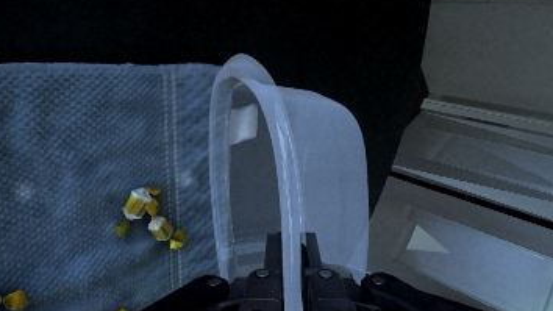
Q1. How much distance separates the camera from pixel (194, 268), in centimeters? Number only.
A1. 44.7

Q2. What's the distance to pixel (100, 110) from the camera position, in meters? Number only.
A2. 0.338

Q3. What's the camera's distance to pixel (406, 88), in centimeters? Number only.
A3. 67.5

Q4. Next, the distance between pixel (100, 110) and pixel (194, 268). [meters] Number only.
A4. 0.189

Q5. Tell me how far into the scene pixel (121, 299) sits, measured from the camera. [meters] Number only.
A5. 0.393

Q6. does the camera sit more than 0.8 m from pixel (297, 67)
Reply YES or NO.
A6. NO

